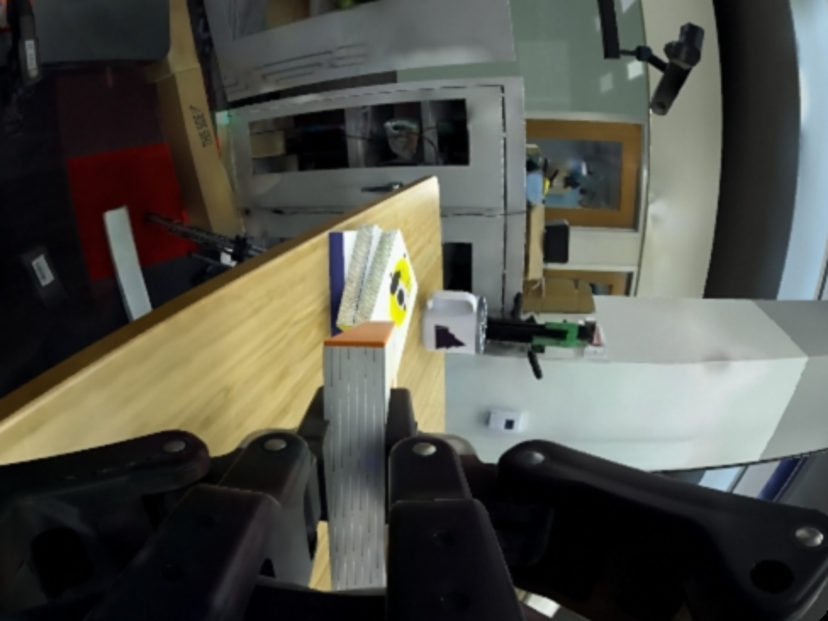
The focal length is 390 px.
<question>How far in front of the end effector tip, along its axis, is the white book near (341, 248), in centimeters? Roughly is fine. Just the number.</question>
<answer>19</answer>
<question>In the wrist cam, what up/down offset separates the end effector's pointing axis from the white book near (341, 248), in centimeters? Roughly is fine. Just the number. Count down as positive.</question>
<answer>-5</answer>
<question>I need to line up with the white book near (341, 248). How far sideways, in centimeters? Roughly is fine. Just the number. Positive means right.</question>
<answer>-3</answer>
